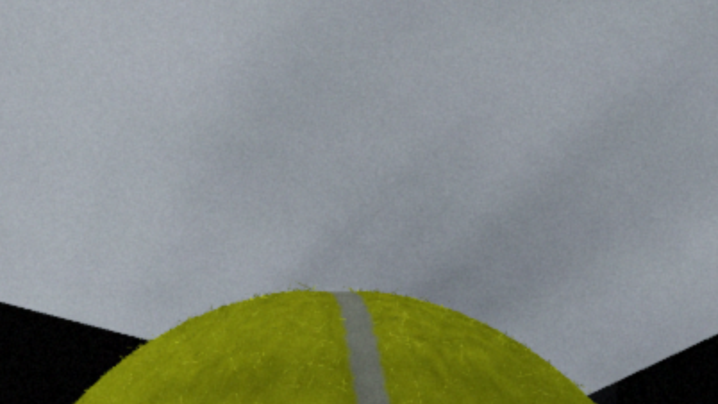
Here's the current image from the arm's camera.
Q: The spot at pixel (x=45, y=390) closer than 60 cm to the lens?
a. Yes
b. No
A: b.
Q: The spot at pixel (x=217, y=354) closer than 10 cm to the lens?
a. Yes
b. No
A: a.
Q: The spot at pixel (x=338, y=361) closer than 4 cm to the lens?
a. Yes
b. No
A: b.
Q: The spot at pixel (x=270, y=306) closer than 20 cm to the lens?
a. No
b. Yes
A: b.
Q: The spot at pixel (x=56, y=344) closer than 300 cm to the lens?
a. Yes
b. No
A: a.
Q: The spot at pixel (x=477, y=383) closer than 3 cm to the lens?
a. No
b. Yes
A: a.
